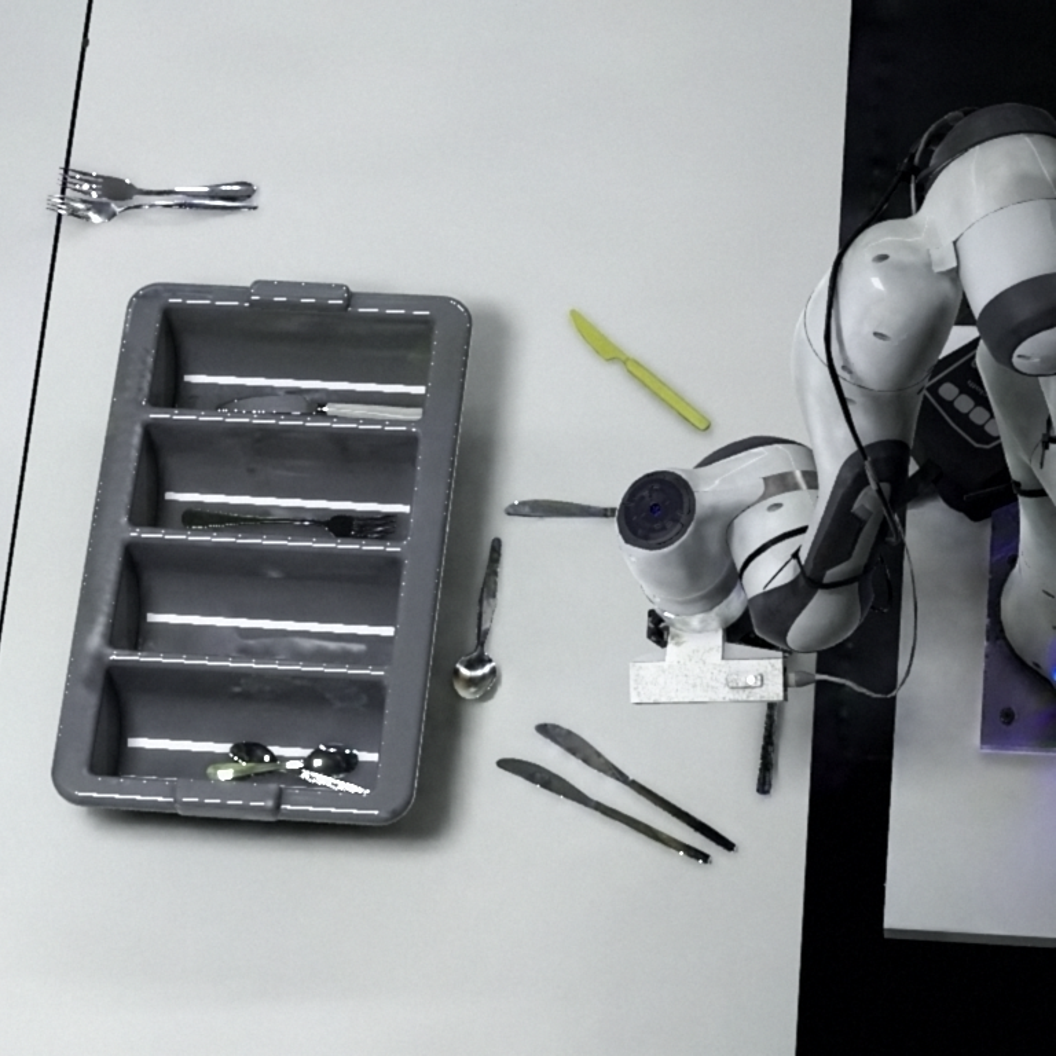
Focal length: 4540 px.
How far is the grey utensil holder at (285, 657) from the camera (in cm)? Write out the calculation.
True span ≈ 32.6 cm
Edge pixels: (89, 529), (442, 573)
Span in the image = √((442 − 89)² + (573 − 529)²) = 356 px
Distance = focal length × true span ÷ span in the image = 4540 × 32.6 ÷ 356 = 415.7 cm
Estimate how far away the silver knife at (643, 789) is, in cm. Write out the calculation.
True span ≈ 21.3 cm
Edge pixels: (541, 723), (735, 849)
Span in the image = √((735 − 541)² + (849 − 723)²) = 231 px
Distance = focal length × true span ÷ span in the image = 4540 × 21.3 ÷ 231 = 418.6 cm
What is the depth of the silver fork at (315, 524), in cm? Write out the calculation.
True span ≈ 20.3 cm
Edge pixels: (181, 520), (395, 527)
Span in the image = √((395 − 181)² + (527 − 520)²) = 214 px
Distance = focal length × true span ÷ span in the image = 4540 × 20.3 ÷ 214 = 430.7 cm
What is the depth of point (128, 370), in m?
4.189
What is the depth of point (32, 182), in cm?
442.0
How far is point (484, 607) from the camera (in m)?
4.147
